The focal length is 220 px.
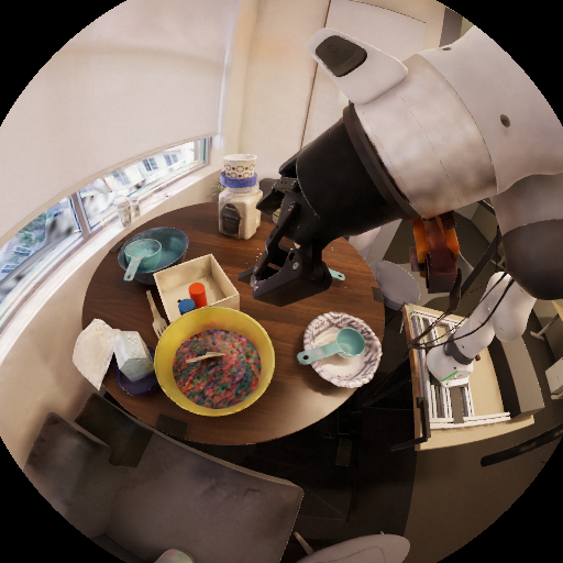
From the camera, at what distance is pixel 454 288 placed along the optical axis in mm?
138

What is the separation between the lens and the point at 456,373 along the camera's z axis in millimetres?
521

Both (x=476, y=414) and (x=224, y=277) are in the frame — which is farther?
(x=476, y=414)

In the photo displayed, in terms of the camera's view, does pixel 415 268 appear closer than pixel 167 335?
Yes

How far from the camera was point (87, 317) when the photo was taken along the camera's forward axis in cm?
34.8

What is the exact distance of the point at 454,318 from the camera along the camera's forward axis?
845 mm

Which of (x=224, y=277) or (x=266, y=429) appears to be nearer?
(x=266, y=429)

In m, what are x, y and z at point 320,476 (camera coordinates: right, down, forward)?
(0.231, 1.153, 0.936)

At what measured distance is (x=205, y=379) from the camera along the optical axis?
29.6 centimetres

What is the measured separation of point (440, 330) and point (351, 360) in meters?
0.69

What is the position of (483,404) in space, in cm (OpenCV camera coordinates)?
(79.6, 48.4, 51.5)

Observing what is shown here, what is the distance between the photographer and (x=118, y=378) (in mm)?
276

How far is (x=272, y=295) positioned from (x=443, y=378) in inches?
29.12

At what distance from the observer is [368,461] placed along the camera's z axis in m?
1.01

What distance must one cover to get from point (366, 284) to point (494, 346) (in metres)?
0.86

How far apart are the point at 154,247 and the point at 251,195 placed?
11.04 inches

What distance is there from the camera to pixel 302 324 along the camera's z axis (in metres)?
0.43
